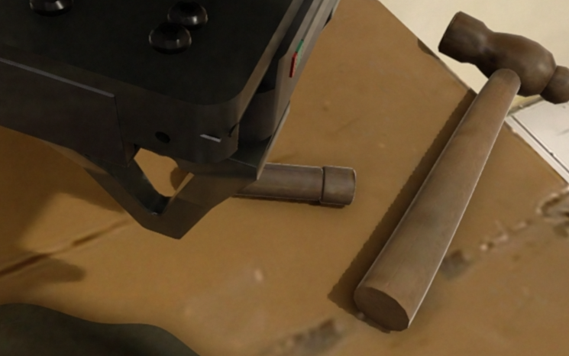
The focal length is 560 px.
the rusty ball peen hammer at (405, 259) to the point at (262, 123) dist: 14.0 cm
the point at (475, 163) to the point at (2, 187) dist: 21.5 cm
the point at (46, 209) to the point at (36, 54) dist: 18.2 cm
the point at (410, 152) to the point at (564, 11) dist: 67.2 cm
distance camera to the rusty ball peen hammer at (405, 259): 22.5 cm
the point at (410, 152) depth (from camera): 29.1 cm
